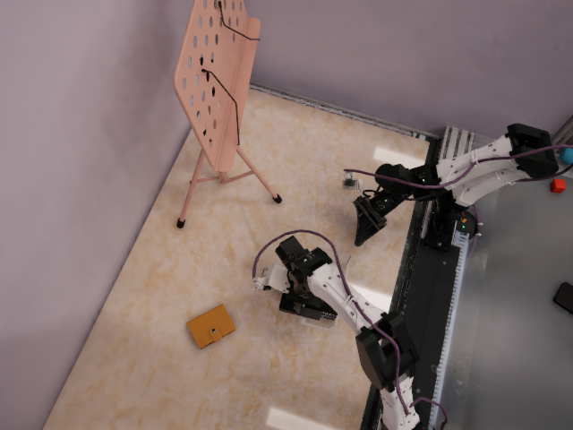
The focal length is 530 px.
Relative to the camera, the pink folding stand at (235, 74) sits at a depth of 1.14 m.
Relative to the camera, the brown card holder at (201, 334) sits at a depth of 1.32 m.
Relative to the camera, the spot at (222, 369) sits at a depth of 1.31 m.
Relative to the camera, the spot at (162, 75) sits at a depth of 1.28 m.
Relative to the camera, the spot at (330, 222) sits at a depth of 1.49 m.
